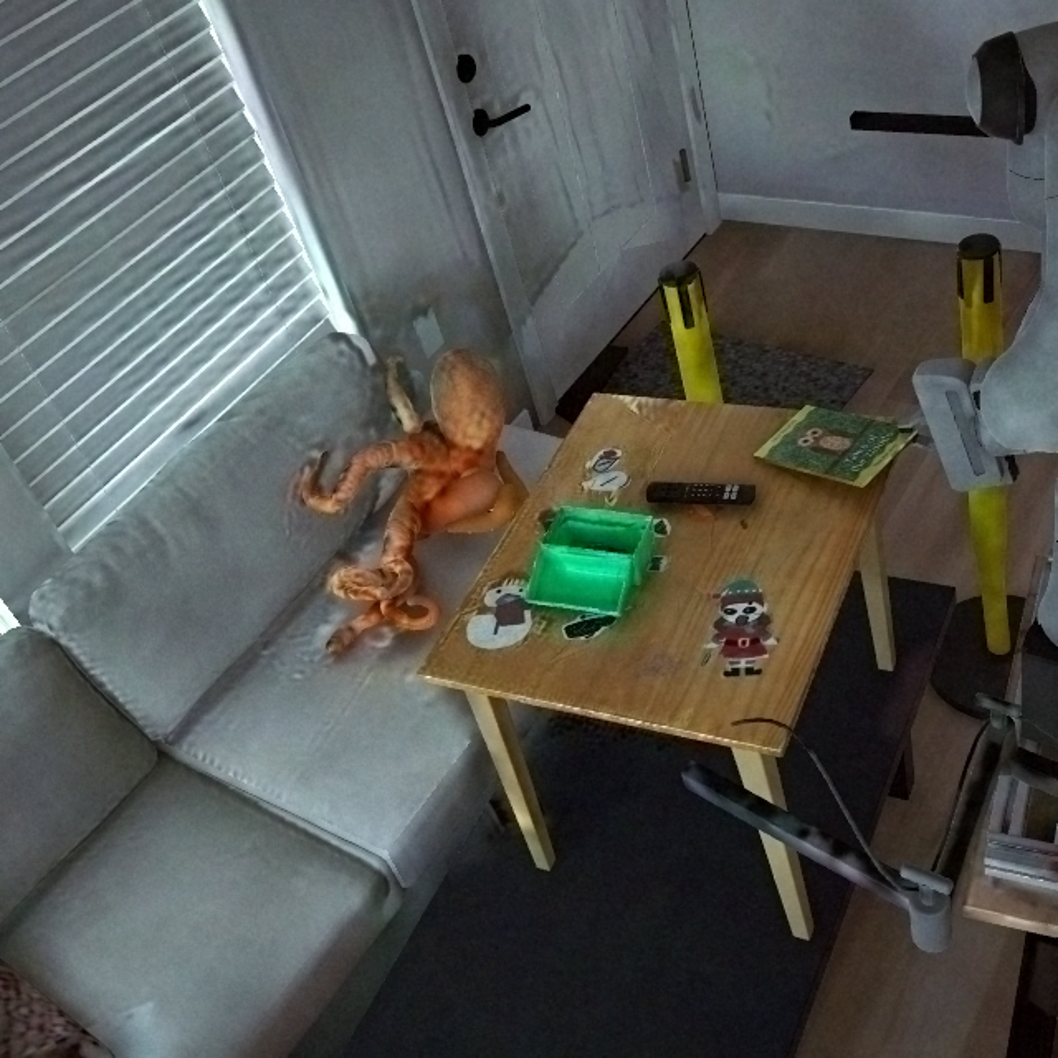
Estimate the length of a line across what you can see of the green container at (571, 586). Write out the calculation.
Real size ≈ 14.9 cm
Opposite edges: (539, 552), (647, 567)
Size in pixels = √((647 - 539)² + (567 - 552)²) = 109 px
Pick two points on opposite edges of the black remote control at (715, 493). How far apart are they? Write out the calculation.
Real size ≈ 15.4 cm
Opposite edges: (646, 492), (755, 494)
Size in pixels = √((755 - 646)² + (494 - 492)²) = 109 px
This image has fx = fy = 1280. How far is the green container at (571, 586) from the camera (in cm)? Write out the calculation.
Depth = focal length × real size / size in pixels = 1280 × 14.9 / 109 = 175.0 cm
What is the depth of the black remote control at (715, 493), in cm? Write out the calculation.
Depth = focal length × real size / size in pixels = 1280 × 15.4 / 109 = 180.8 cm
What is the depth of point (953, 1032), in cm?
213.1
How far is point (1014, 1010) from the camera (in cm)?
205.4
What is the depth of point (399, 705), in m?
2.371
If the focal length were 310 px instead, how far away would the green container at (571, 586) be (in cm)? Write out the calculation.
Depth = focal length × real size / size in pixels = 310 × 14.9 / 109 = 42.4 cm
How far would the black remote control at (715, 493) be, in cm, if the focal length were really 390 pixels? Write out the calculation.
Depth = focal length × real size / size in pixels = 390 × 15.4 / 109 = 55.1 cm
